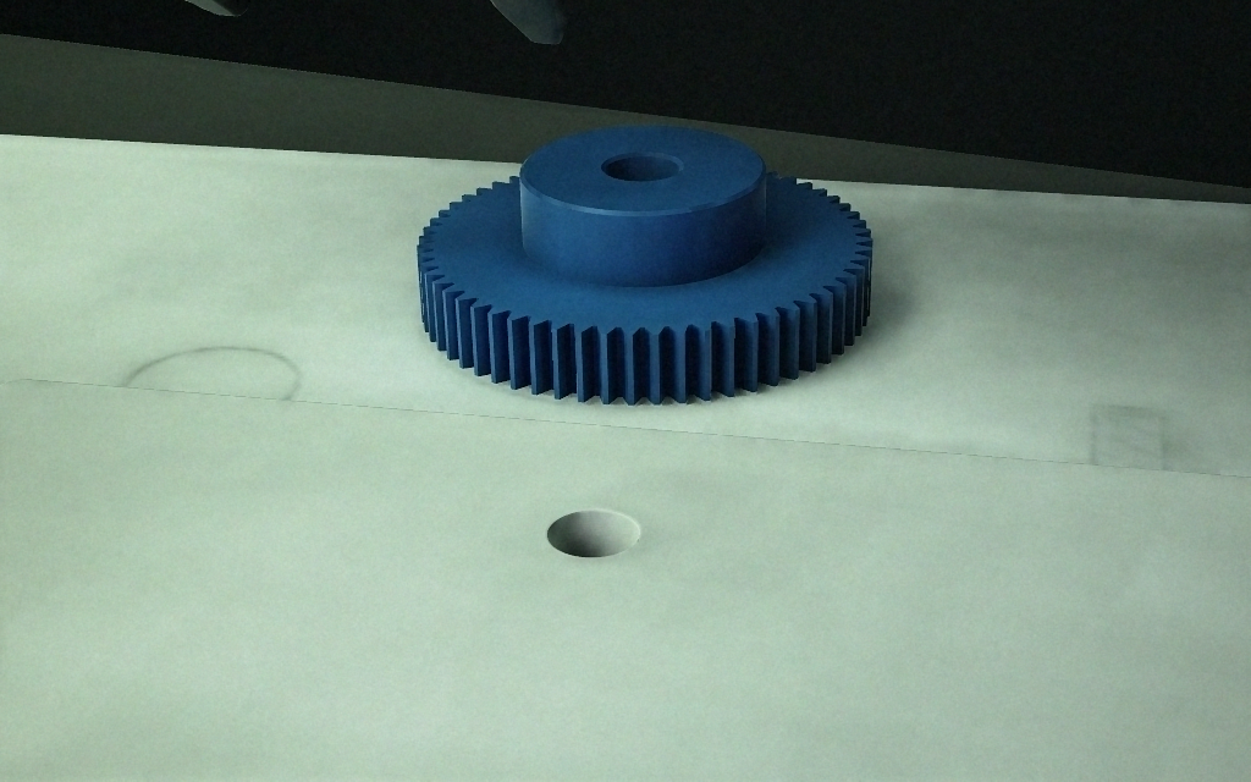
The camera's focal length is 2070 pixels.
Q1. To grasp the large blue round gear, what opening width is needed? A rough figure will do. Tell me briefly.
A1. The span of the large blue round gear from edge to edge is 0.06 metres.

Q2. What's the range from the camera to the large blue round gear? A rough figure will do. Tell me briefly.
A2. The large blue round gear has a depth from the camera of 0.27 metres.

